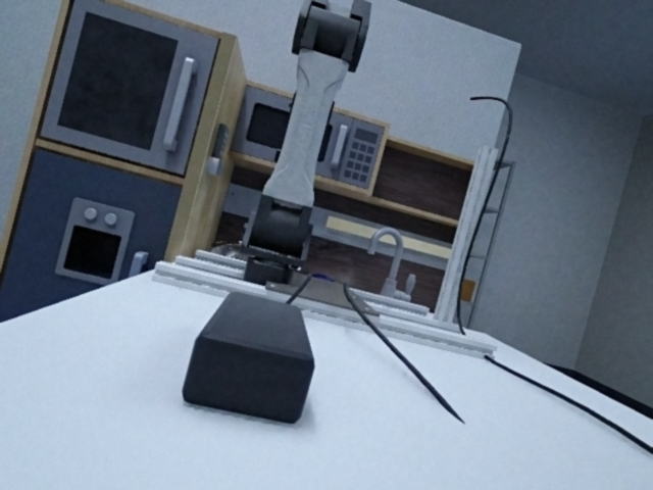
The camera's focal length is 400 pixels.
[request] The appliance door @ (119, 91) and the power supply @ (263, 358): which is further from the camera?
[reply] the appliance door
[request] Can you see whether the tap spout @ (396, 259) or point (302, 361) is farther from the camera?
[reply] the tap spout @ (396, 259)
[request] How far into the scene is point (109, 247), counting from the camera, in centimetres?
[reply] approximately 77 centimetres
